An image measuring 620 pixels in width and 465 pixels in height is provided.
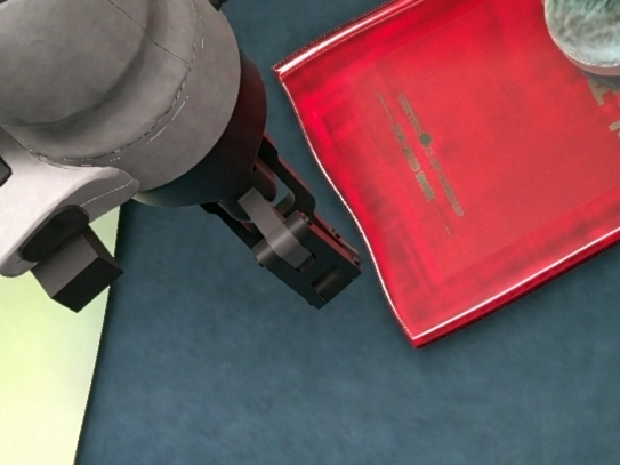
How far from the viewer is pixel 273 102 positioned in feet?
4.494

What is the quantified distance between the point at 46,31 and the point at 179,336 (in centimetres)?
38.7

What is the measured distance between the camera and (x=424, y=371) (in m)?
1.310

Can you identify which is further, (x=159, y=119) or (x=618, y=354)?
(x=618, y=354)

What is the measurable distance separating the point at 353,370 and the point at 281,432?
4.4 cm

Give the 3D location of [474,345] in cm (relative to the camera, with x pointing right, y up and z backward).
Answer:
(7.4, -5.1, -130.5)

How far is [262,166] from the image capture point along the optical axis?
3.892 feet

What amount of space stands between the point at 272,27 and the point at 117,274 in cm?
27.0

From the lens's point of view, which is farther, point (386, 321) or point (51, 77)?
point (386, 321)

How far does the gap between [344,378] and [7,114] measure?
0.335m

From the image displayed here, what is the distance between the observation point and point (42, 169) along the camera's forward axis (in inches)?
43.28

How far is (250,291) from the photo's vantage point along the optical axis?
4.428 feet

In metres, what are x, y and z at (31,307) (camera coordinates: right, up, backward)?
(-0.132, -0.036, -1.382)

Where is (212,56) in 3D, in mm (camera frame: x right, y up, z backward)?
(-36, 66, -1093)

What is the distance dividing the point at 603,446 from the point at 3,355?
11.65 inches

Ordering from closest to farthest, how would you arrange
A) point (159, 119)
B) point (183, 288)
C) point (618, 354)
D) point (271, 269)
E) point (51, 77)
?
point (51, 77) → point (159, 119) → point (271, 269) → point (618, 354) → point (183, 288)

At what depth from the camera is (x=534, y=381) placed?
1.291 metres

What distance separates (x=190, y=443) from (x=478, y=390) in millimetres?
140

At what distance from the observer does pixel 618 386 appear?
4.188 ft

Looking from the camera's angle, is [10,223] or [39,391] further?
[39,391]

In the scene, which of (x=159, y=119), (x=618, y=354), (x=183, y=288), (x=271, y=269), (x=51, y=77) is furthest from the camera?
(x=183, y=288)

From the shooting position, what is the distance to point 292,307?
1.340 metres

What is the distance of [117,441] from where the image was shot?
53.33 inches
